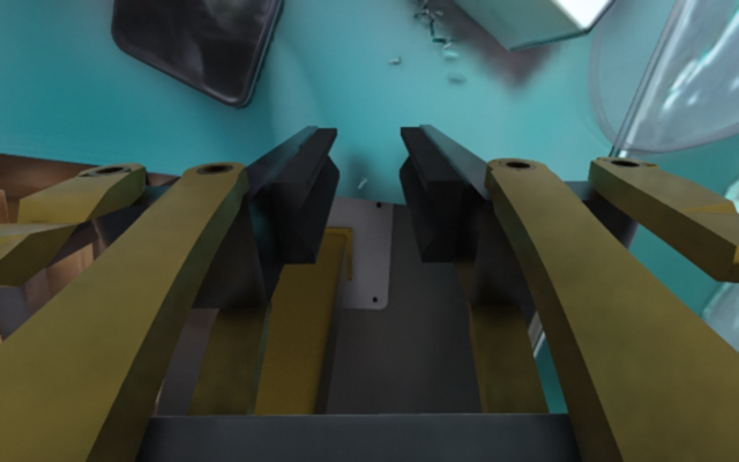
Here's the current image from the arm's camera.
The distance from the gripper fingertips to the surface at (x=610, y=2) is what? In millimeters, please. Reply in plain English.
Distance from the claw tips to the surface at (x=610, y=2) is estimated at 99 mm.

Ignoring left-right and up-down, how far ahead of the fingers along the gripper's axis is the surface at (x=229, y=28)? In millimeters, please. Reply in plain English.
The approach-axis offset between the TCP and the surface at (x=229, y=28) is 80 mm.

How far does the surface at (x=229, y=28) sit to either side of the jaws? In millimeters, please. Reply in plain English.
Seen from the wrist camera, the surface at (x=229, y=28) is offset from the fingertips by 78 mm to the left.

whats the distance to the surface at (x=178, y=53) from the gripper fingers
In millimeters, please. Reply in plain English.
From the end effector fingertips to the surface at (x=178, y=53) it is 142 mm.

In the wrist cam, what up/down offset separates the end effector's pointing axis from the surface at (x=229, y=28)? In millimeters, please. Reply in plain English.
In the tool frame, the up-or-down offset from the tool line to the surface at (x=229, y=28) is 51 mm up.

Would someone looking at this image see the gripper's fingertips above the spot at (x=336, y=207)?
Yes.

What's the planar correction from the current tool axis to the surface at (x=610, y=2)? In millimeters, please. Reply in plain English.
Aligning the claw with the surface at (x=610, y=2) in the gripper's frame takes 85 mm to the right and 51 mm up.

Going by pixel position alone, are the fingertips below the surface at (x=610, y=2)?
Yes.

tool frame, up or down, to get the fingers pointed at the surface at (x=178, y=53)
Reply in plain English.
In the gripper's frame, the vertical direction toward the surface at (x=178, y=53) is up.

